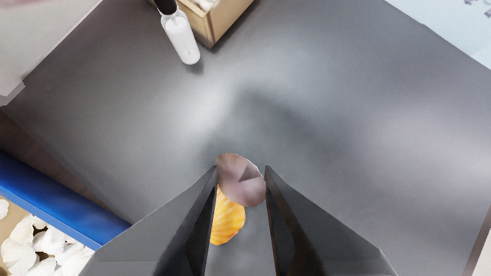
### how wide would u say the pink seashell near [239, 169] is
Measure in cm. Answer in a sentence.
The pink seashell near [239, 169] measures 3.3 centimeters across.

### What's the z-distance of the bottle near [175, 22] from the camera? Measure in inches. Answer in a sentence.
From where the picture was taken, the bottle near [175, 22] is about 5.4 inches away.

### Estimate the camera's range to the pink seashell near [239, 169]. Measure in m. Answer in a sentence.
In this image, the depth of the pink seashell near [239, 169] is roughly 0.111 meters.

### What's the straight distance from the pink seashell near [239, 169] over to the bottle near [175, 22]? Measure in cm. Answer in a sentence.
Measured in 3D, the distance from the pink seashell near [239, 169] to the bottle near [175, 22] is 13.9 centimeters.

